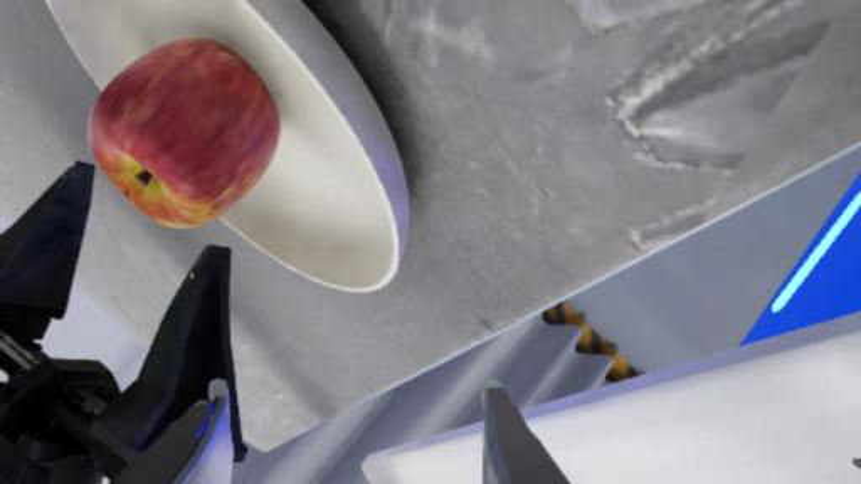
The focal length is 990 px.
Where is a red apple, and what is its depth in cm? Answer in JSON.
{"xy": [177, 142], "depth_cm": 36.2}
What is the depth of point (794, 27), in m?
0.21
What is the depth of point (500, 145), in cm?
32.6
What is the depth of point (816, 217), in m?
1.39
